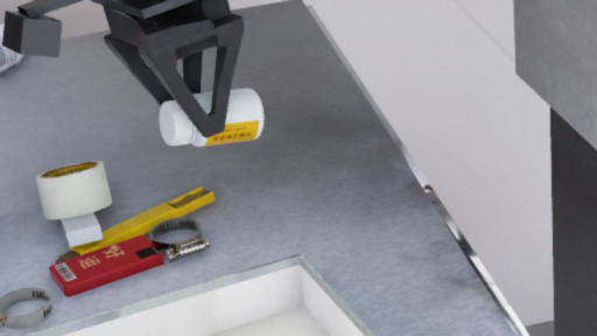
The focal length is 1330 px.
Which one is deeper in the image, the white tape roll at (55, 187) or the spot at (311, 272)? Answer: I'd go with the white tape roll at (55, 187).
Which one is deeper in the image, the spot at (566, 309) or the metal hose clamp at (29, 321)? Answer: I'd go with the spot at (566, 309).
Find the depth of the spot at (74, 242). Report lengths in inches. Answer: About 35.0 inches.
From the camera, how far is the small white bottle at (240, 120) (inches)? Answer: It's roughly 34.6 inches from the lens.
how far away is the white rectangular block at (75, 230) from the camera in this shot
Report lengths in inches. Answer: 35.0 inches.
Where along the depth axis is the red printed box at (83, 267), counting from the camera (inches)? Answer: I'd say 34.3 inches.
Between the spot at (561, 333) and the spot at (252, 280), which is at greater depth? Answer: The more distant is the spot at (561, 333).
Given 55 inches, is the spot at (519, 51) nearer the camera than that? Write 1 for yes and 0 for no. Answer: 1
